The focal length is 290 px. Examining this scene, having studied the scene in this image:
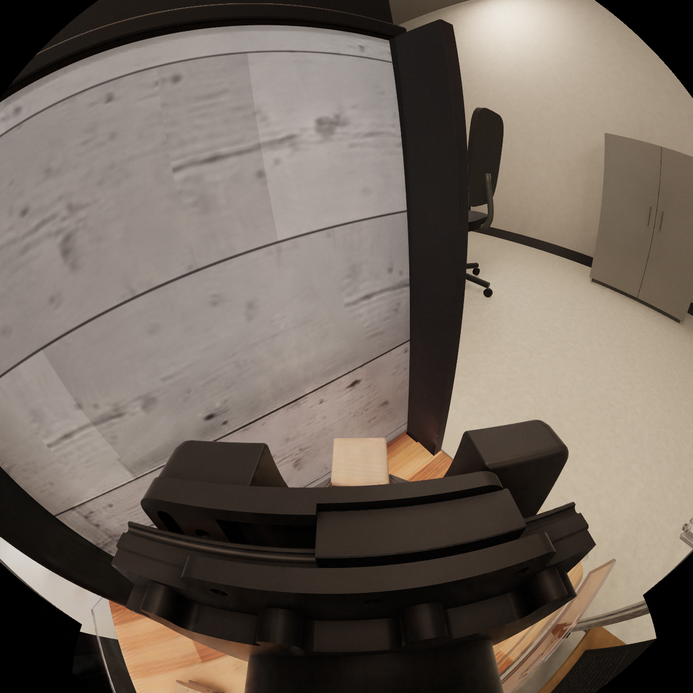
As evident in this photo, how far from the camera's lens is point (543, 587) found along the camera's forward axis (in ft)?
0.083

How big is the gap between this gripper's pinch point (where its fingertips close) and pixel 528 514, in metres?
0.113

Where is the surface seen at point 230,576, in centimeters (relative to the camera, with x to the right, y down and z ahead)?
(-1.4, 2.8, 2.6)

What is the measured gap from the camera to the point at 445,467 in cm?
26.6

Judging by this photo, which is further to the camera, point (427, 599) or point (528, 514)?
point (528, 514)

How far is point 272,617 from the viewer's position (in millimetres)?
27

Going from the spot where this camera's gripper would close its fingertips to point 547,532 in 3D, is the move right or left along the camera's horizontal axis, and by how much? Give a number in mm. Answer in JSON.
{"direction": "right", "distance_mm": 25}

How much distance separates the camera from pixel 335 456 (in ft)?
0.472

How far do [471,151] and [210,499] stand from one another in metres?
1.540

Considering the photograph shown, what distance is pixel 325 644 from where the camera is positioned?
0.088ft

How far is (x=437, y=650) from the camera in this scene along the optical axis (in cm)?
2.8

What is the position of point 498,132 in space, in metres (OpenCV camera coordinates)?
(0.851, -1.195, 1.177)

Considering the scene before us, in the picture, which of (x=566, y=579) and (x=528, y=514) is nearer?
(x=566, y=579)

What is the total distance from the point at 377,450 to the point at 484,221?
68.91 inches

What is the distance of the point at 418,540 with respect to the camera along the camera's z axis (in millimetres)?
31

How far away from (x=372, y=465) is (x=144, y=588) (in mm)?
119

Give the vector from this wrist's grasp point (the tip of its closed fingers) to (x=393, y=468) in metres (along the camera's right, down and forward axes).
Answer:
(0.041, 0.047, 0.125)

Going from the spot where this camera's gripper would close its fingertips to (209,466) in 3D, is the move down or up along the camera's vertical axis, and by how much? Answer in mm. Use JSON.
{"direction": "up", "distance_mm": 54}

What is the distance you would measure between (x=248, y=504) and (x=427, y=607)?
2.9cm

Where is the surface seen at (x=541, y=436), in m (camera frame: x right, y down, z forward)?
(0.037, 0.017, 0.045)

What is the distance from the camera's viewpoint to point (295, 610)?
0.028 metres

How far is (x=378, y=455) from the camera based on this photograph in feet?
0.469

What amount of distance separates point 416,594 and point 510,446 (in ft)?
0.100
